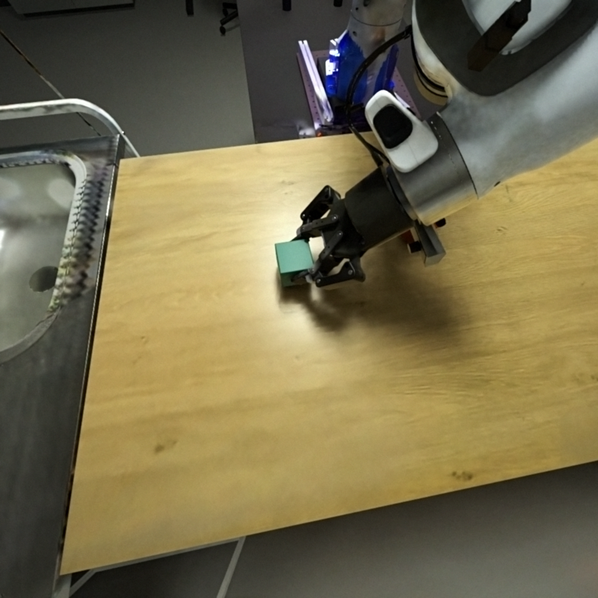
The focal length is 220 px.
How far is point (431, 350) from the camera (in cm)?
33.7
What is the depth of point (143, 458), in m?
0.289
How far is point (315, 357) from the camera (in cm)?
33.3
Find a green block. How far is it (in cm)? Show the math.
Position in the image: (301, 260)
Edge pixels: (277, 265), (312, 259)
Apparent size = √((312 − 277)² + (265 − 259)²) = 36 px
Actual size ≈ 5.1 cm
Depth = focal length × actual size ÷ apparent size = 220 × 5.1 ÷ 36 = 31.2 cm
